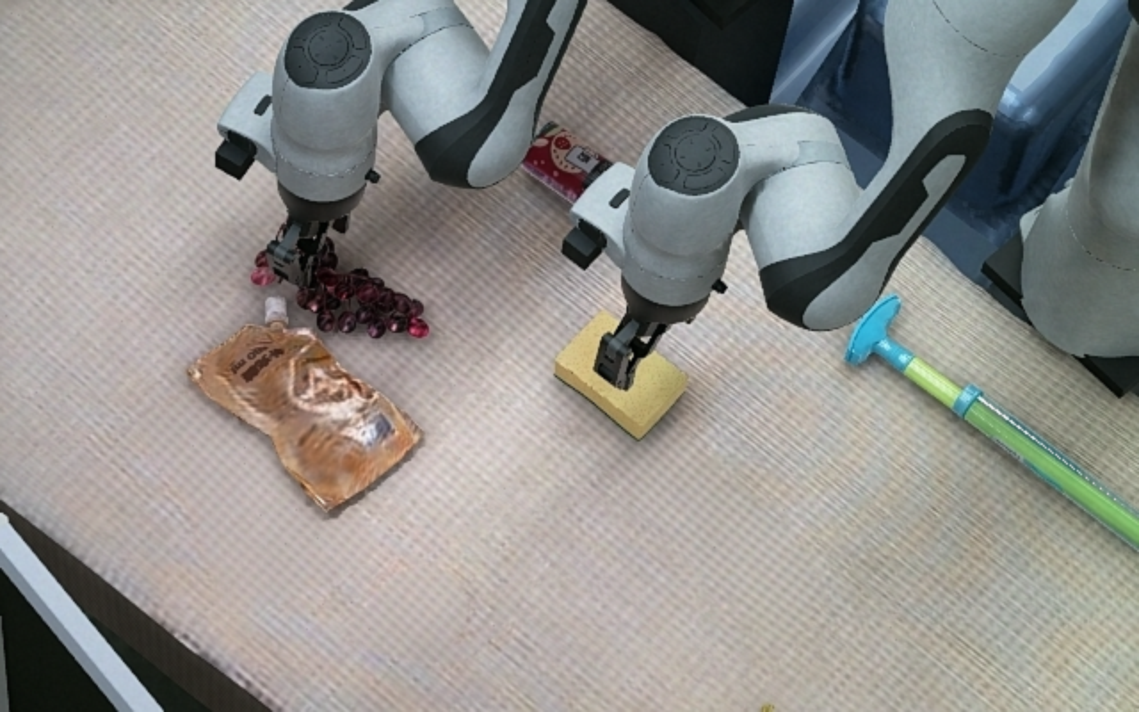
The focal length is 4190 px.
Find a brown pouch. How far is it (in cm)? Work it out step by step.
Position in the image: (337, 417)
Edges: (234, 334), (379, 475)
Size in the image = sqrt((379 - 234)^2 + (475 - 334)^2) = 202 px
True size: about 18.3 cm
Depth = focal length * true size / size in the image = 4190 * 18.3 / 202 = 379.6 cm
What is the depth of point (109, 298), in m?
3.644
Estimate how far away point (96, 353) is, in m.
3.618
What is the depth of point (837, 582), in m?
3.580
